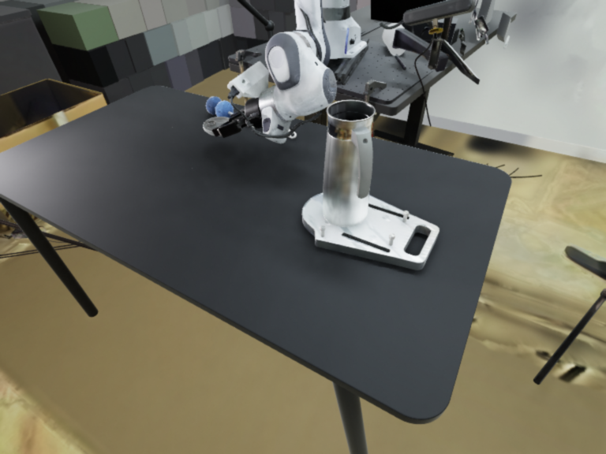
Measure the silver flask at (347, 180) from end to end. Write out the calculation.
Real span ≈ 24.2 cm
Edge pixels: (345, 226), (351, 100)
Span in the image = sqrt((351 - 345)^2 + (226 - 100)^2) = 126 px
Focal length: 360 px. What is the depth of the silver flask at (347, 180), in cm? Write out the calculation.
Distance = focal length * real span / span in the image = 360 * 24.2 / 126 = 69.1 cm
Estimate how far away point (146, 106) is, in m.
1.254
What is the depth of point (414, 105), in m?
2.159
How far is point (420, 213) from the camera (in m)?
0.792
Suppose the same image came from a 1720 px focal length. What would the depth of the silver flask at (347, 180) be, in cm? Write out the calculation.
Distance = focal length * real span / span in the image = 1720 * 24.2 / 126 = 330.3 cm
